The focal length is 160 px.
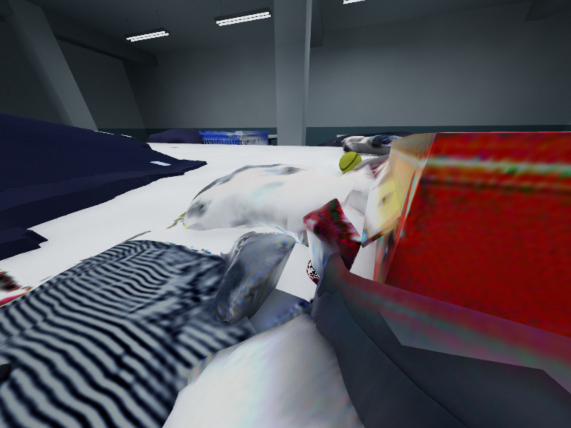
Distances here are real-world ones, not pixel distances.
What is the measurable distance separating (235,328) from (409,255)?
117 mm

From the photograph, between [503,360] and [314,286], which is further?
[314,286]

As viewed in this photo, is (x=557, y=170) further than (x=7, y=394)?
No

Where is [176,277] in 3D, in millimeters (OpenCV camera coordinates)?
(-105, 61, 159)

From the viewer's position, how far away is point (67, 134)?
47.8cm

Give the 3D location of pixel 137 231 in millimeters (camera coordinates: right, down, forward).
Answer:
(-222, 26, 248)

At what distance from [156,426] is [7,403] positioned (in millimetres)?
75

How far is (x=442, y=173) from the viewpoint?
69mm

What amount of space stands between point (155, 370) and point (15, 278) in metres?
0.222

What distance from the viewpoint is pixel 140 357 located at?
0.312 feet

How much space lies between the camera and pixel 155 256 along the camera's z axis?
0.181m

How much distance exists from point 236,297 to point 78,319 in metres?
0.121

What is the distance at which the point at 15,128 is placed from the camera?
40.7cm

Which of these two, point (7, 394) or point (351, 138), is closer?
point (7, 394)

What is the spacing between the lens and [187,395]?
71 millimetres

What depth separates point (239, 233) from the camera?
0.241m

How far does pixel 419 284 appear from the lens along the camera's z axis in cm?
9.7
